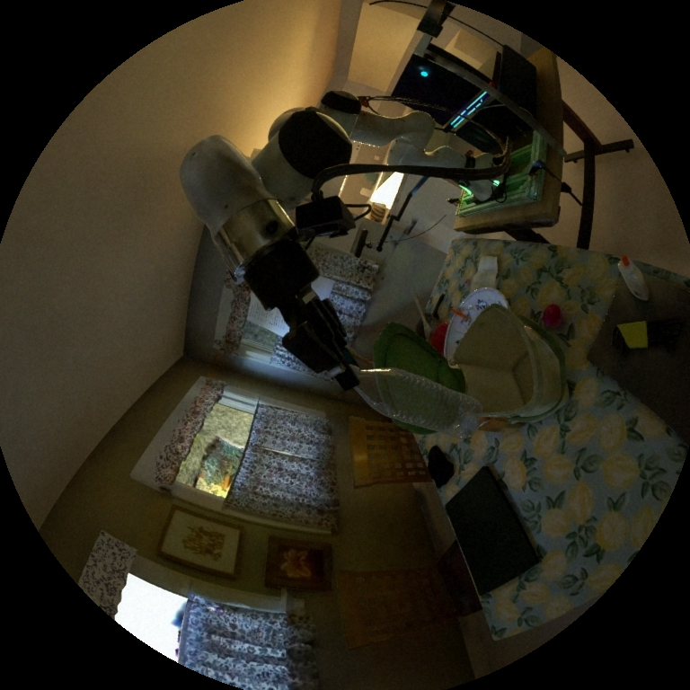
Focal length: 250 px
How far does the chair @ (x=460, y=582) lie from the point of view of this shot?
25.8 inches

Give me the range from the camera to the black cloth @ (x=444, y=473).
27.9 inches

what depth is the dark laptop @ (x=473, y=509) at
21.1 inches

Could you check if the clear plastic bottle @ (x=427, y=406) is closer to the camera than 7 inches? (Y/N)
N

